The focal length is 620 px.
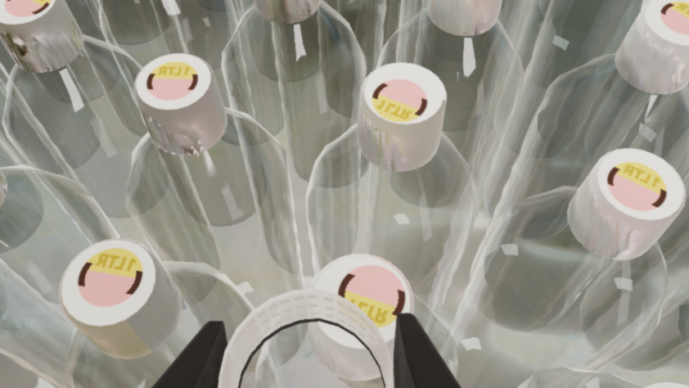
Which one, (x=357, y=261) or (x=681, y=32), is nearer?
(x=357, y=261)

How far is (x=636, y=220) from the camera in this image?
182 millimetres

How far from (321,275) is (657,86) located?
0.157 m

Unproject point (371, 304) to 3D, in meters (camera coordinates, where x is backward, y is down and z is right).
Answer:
(-0.158, 0.029, 0.007)

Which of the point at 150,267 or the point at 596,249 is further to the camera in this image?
the point at 596,249

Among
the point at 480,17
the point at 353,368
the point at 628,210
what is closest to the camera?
the point at 353,368

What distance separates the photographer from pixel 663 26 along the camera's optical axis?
0.224 m

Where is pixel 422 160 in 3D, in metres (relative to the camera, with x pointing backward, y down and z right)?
(-0.209, -0.011, 0.026)

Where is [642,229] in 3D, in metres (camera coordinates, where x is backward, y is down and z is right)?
(-0.184, 0.011, 0.089)

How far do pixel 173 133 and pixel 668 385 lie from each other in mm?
168

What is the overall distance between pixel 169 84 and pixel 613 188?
0.485ft

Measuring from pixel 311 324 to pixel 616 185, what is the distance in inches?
4.03

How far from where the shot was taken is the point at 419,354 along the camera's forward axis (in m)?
0.099

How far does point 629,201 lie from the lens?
0.185 metres

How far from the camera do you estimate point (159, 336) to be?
7.04 inches

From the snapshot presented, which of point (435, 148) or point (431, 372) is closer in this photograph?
point (431, 372)

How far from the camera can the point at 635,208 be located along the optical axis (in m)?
0.183

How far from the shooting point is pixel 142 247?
0.571 feet

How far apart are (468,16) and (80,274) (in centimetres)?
16.7

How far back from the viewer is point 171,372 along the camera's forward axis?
9.8cm

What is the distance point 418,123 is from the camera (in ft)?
0.628

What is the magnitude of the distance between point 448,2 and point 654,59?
79 millimetres

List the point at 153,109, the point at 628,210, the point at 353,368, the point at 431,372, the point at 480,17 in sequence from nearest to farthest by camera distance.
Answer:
1. the point at 431,372
2. the point at 353,368
3. the point at 628,210
4. the point at 153,109
5. the point at 480,17
